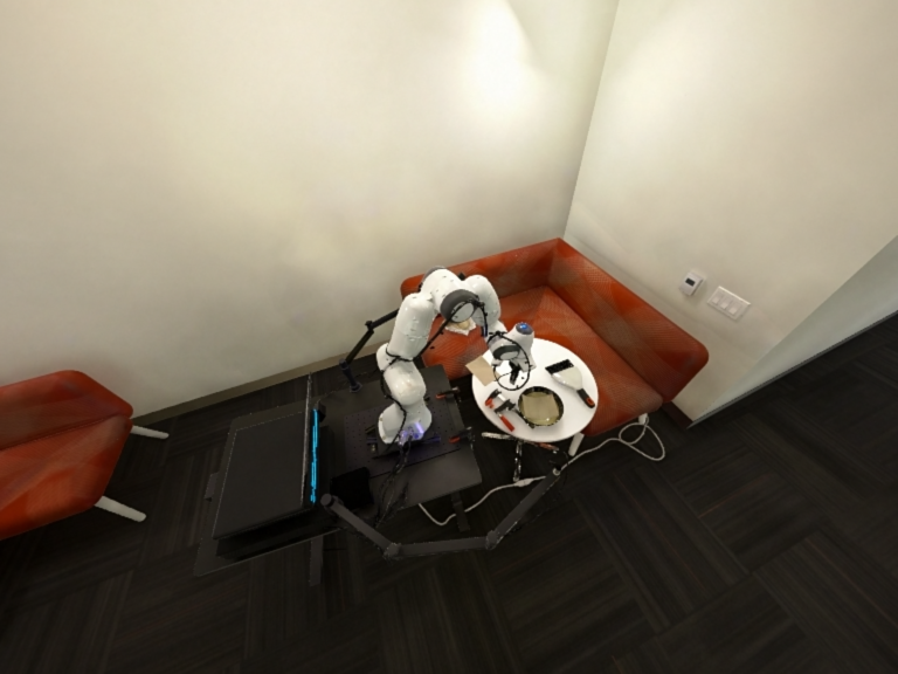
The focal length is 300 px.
estimated width of the bowl ... 0.2 m.
deeper object, the laptop vs the bowl ... The bowl.
the brush at x=561, y=373–the laptop at x=267, y=481 distance ... 1.3 m.
